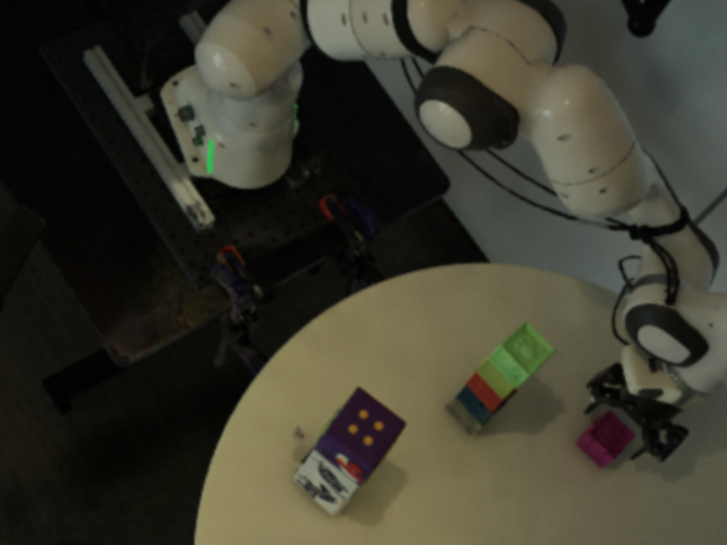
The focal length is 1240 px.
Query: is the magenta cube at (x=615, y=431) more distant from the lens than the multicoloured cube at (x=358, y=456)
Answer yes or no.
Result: yes
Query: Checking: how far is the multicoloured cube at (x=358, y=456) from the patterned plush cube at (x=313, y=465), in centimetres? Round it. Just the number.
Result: 13
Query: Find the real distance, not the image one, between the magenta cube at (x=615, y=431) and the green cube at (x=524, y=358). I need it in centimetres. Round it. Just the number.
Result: 30
